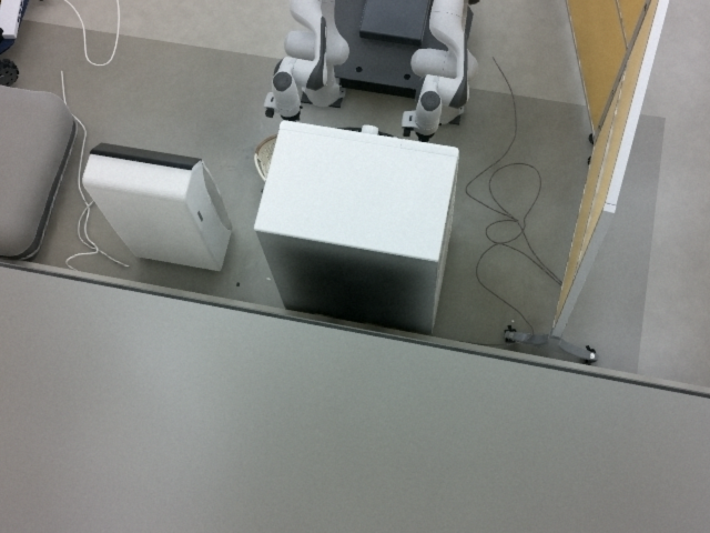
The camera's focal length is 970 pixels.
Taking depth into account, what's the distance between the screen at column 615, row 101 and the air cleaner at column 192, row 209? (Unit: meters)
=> Around 1.50 m
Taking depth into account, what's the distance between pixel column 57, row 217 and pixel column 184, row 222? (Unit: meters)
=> Around 0.87 m
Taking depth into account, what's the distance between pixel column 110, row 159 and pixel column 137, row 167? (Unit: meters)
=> Around 0.10 m
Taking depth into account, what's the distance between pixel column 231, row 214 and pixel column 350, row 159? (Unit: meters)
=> Around 0.98 m
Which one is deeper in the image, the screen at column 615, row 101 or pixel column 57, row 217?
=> Pixel column 57, row 217
